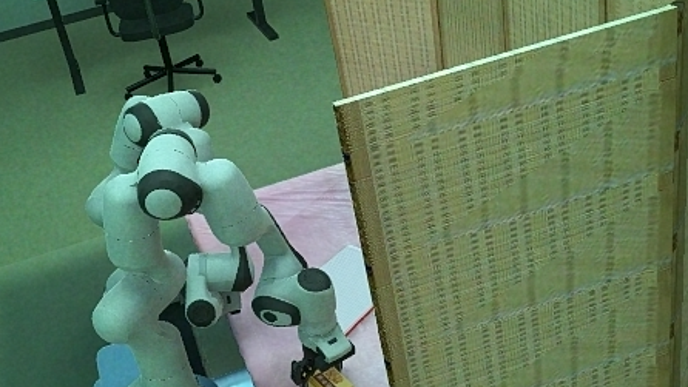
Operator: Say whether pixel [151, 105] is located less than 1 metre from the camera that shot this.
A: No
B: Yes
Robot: A
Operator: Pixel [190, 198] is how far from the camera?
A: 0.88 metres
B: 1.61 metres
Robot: B
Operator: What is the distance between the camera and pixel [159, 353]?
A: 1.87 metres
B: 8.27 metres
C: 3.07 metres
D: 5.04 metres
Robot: A
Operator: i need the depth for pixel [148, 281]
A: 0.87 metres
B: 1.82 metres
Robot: B
